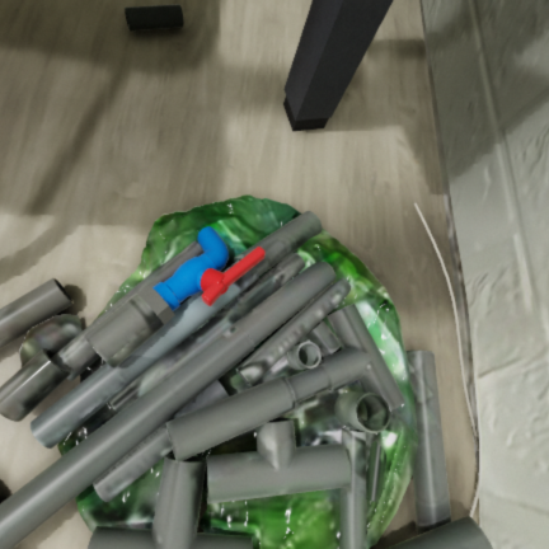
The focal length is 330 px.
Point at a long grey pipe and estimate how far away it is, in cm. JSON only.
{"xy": [83, 472], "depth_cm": 20.7}
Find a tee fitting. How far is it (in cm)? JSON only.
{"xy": [276, 456], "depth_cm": 23.5}
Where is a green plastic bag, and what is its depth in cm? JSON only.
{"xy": [398, 453], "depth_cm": 25.1}
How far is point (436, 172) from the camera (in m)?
0.383
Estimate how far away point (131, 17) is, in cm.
35.7
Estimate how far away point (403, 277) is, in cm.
33.2
